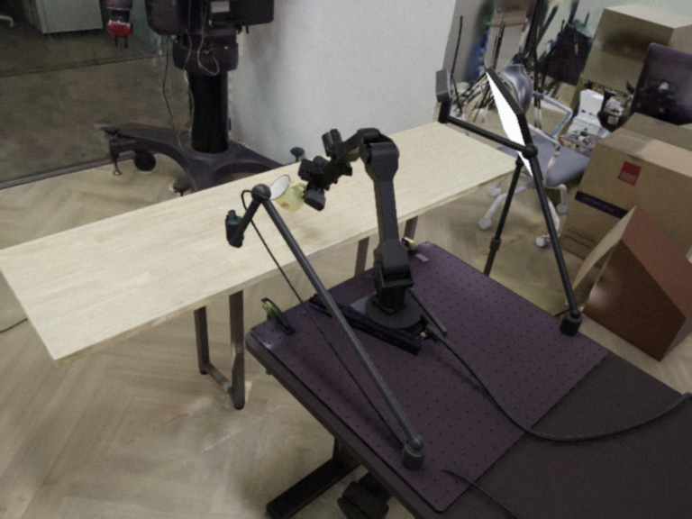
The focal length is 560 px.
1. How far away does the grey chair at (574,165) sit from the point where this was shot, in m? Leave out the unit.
3.05
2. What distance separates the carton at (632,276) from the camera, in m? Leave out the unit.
2.43
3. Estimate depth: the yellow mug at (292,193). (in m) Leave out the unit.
1.72
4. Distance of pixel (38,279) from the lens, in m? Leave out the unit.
1.52
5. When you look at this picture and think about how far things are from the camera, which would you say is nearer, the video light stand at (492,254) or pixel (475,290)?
pixel (475,290)
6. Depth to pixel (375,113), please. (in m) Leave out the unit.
3.35
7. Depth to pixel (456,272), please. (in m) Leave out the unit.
1.60
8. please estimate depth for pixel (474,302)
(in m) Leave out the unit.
1.49
